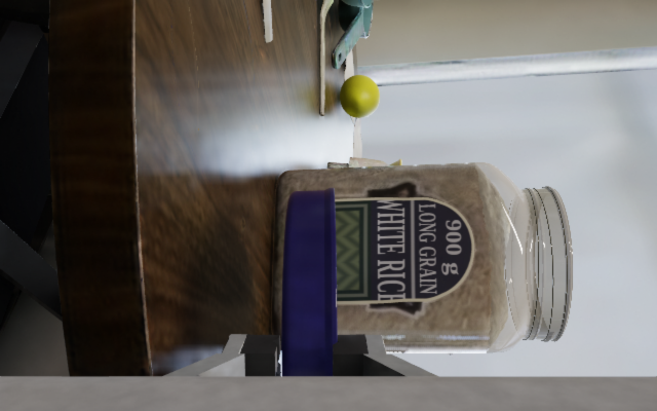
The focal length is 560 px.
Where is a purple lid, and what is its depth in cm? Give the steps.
Pixel: (300, 348)
Endpoints: (282, 282), (336, 282)
Size in pixels = 336 - 282 = 54 px
Physical size ≈ 1.6 cm
Distance = focal length × physical size / size in pixels = 560 × 1.6 / 54 = 16.6 cm
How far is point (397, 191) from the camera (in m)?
0.294
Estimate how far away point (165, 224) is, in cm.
17.1
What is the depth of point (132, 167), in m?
0.152
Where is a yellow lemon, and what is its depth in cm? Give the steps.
Pixel: (359, 97)
Endpoints: (359, 75), (359, 118)
Size in pixels = 118 - 75 = 43 px
Physical size ≈ 4.6 cm
Distance = focal length × physical size / size in pixels = 560 × 4.6 / 43 = 59.9 cm
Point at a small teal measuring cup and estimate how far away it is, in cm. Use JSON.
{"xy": [354, 15], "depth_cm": 60.1}
